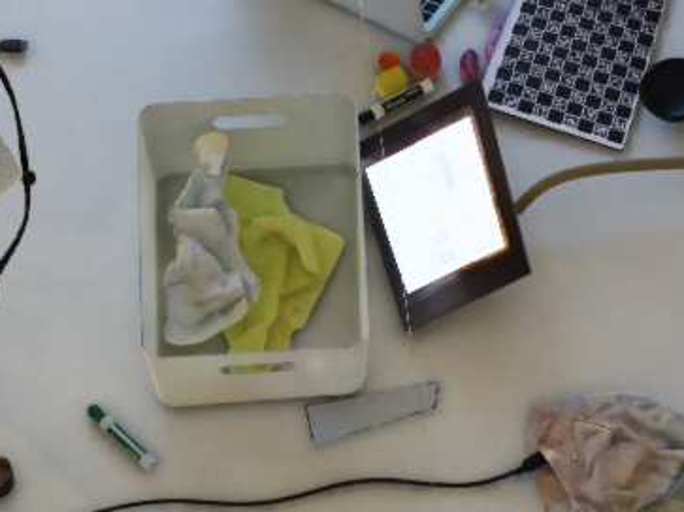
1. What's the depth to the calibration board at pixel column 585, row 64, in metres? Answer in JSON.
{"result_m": 4.69}
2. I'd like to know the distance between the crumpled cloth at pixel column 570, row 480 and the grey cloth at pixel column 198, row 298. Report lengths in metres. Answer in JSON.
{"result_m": 0.54}
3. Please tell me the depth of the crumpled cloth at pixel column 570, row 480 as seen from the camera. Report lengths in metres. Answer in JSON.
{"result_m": 4.34}
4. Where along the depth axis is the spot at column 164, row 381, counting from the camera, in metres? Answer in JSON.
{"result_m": 4.38}
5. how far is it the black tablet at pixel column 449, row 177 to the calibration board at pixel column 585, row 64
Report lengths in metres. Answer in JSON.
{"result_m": 0.29}
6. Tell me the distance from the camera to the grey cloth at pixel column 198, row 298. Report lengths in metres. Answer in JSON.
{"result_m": 4.44}
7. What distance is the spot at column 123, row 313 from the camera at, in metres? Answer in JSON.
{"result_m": 4.54}
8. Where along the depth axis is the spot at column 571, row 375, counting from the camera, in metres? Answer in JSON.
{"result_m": 4.47}
